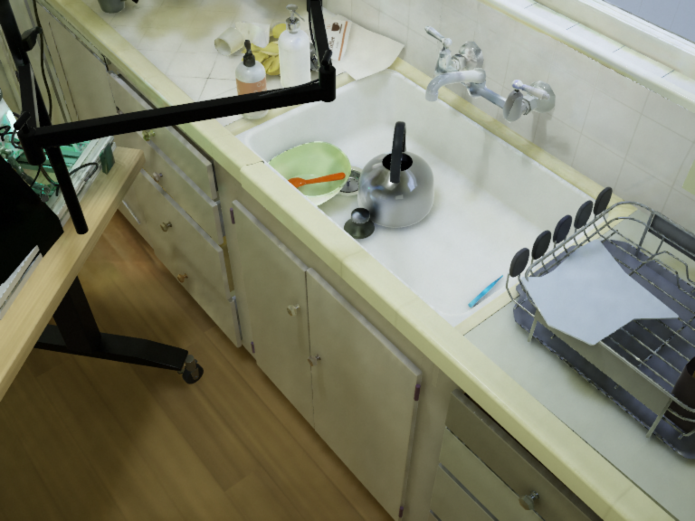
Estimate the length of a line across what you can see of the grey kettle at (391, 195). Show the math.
Physical span ≈ 18.9 cm
Endpoints: (372, 222), (420, 156)
Span in pixels = √((420 − 372)² + (222 − 156)²) = 82 px
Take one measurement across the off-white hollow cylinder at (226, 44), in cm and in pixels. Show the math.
Physical span ≈ 7.5 cm
Endpoints: (219, 52), (239, 32)
Span in pixels = √((239 − 219)² + (52 − 32)²) = 28 px
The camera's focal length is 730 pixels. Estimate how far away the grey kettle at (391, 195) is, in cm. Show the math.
Depth = focal length × physical span / span in pixels = 730 × 18.9 / 82 = 168.3 cm
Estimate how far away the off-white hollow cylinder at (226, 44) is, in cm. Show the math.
Depth = focal length × physical span / span in pixels = 730 × 7.5 / 28 = 195.5 cm
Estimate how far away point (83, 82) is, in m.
2.249
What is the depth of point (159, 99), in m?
1.765
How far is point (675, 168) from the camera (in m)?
1.387
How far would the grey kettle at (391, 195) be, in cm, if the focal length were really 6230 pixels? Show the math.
Depth = focal length × physical span / span in pixels = 6230 × 18.9 / 82 = 1435.9 cm
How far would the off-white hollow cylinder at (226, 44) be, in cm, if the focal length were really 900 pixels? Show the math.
Depth = focal length × physical span / span in pixels = 900 × 7.5 / 28 = 241.1 cm
